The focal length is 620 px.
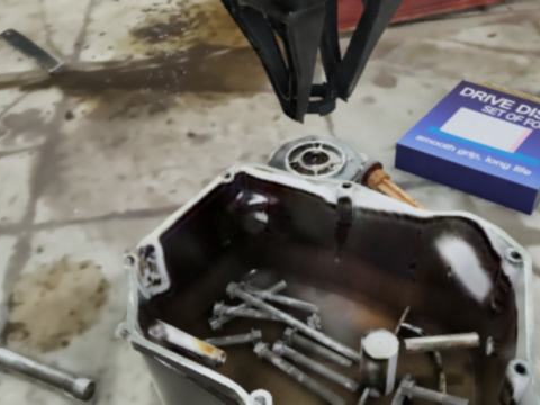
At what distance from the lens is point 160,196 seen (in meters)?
0.565

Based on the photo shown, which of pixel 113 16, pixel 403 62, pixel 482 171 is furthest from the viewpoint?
pixel 113 16

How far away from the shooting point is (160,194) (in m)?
0.568

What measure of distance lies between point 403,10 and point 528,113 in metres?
0.272

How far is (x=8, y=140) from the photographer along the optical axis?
649mm

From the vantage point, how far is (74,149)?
629mm

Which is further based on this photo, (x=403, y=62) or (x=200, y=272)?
(x=403, y=62)

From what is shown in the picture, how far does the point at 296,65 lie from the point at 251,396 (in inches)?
6.13

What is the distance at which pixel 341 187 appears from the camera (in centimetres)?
40.6

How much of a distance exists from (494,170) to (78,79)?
1.585 ft

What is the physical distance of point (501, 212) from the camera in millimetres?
522

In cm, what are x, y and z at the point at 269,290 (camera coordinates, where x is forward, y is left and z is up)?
(45.0, 0.0, -6.4)

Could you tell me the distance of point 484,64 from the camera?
70.3cm

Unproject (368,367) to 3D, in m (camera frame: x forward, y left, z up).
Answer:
(0.379, -0.060, -0.101)

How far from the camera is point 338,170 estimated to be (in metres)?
0.554

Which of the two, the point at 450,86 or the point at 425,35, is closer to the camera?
the point at 450,86

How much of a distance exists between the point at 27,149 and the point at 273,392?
0.384 meters
